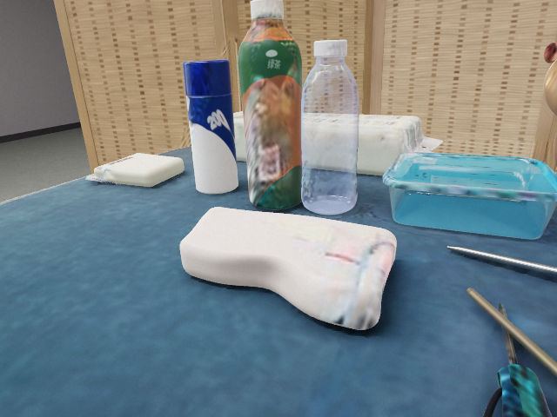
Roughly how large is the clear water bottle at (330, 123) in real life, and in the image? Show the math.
True span ≈ 14.8 cm
Edge pixels: (330, 56), (330, 214)
Span in pixels = 214 - 56 = 158 px
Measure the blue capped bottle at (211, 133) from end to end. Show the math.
True span ≈ 11.3 cm
Edge pixels: (209, 95), (216, 193)
Span in pixels = √((216 - 209)² + (193 - 95)²) = 98 px
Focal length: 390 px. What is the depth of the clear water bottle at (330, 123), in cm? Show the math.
Distance = focal length × true span / span in pixels = 390 × 14.8 / 158 = 36.5 cm
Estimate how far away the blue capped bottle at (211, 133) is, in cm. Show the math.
Distance = focal length × true span / span in pixels = 390 × 11.3 / 98 = 45.0 cm
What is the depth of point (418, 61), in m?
1.17
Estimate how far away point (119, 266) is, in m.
0.32
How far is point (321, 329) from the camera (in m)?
0.24
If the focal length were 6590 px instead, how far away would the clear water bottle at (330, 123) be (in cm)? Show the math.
Distance = focal length × true span / span in pixels = 6590 × 14.8 / 158 = 617.3 cm
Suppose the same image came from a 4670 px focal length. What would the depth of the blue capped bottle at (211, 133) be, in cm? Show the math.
Distance = focal length × true span / span in pixels = 4670 × 11.3 / 98 = 538.5 cm
